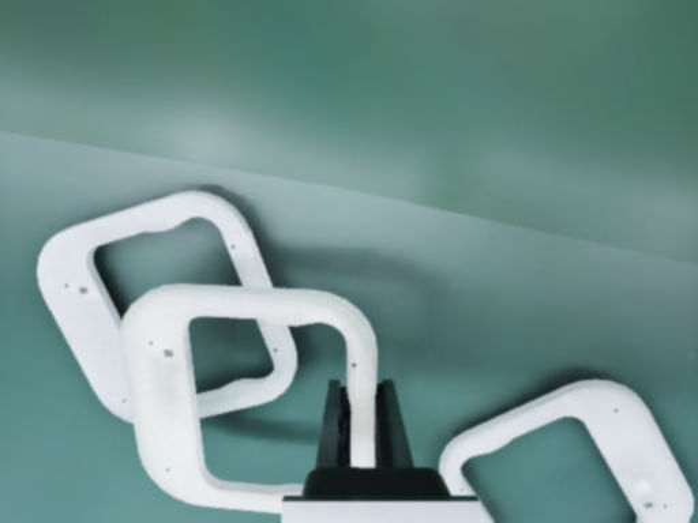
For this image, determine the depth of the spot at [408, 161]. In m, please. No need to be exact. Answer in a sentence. The spot at [408, 161] lies at roughly 0.18 meters from the camera.
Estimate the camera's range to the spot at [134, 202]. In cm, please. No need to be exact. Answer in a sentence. The distance between the lens and the spot at [134, 202] is 19 centimeters.
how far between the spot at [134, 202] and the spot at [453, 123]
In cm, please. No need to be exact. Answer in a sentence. Measured point to point, the spot at [134, 202] and the spot at [453, 123] are 13 centimeters apart.
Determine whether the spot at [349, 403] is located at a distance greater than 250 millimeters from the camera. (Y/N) N.
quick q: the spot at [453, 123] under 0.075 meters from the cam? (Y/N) N.
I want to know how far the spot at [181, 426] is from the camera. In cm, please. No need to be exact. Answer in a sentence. The spot at [181, 426] sits 18 centimeters from the camera.
